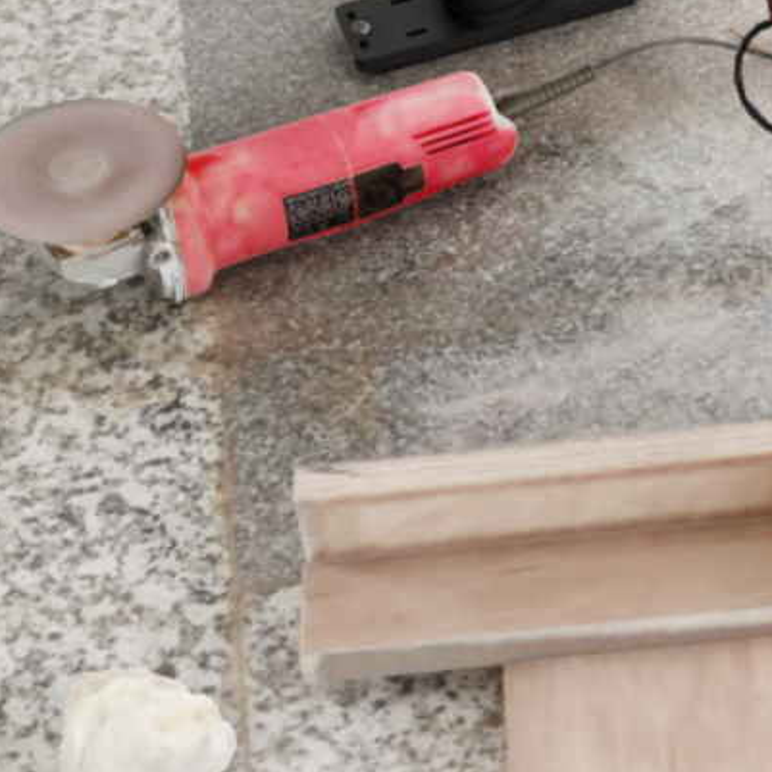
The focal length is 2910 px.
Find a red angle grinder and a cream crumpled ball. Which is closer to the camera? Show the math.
Red angle grinder: at (43, 162), depth ≈ 168.9 cm
Cream crumpled ball: at (110, 734), depth ≈ 140.9 cm
Compare the depths: 140.9 < 168.9
Answer: cream crumpled ball
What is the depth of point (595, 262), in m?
1.731
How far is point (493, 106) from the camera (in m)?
1.770
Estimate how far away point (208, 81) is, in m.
1.914
